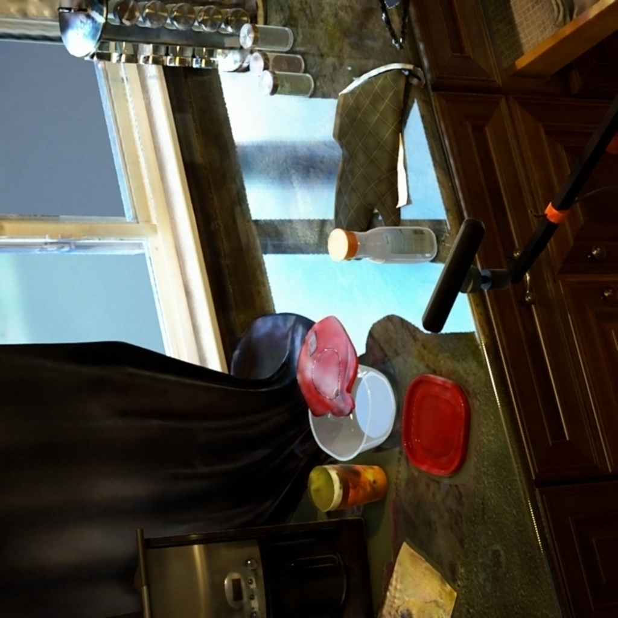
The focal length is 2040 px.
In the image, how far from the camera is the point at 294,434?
11.605 feet

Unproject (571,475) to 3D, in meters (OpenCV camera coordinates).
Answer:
(0.417, 0.264, 3.250)

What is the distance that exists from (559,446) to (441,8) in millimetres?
783

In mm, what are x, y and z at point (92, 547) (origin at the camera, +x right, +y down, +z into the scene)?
(-354, 390, 3338)

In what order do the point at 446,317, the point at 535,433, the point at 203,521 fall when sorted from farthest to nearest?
the point at 203,521
the point at 535,433
the point at 446,317

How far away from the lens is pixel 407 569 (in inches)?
133.23

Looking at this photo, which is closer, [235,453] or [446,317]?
[446,317]

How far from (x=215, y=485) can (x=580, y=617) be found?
26.84 inches

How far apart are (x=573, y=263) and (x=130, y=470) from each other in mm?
821

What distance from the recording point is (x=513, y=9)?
357.8 cm

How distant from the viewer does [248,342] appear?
12.200ft

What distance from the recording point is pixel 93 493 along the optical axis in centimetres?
336.0

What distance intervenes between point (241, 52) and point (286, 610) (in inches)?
40.46

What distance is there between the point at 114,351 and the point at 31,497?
33.6 centimetres

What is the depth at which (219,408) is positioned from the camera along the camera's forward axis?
356.0cm

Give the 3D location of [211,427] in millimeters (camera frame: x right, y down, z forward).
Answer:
(-167, 204, 3506)

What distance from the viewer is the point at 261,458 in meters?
3.516

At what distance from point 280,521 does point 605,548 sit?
598mm

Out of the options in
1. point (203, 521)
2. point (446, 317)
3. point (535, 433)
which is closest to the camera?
point (446, 317)

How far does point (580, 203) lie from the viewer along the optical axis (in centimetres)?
348.1

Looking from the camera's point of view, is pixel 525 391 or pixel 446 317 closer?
pixel 446 317

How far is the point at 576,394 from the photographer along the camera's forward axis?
10.892 ft
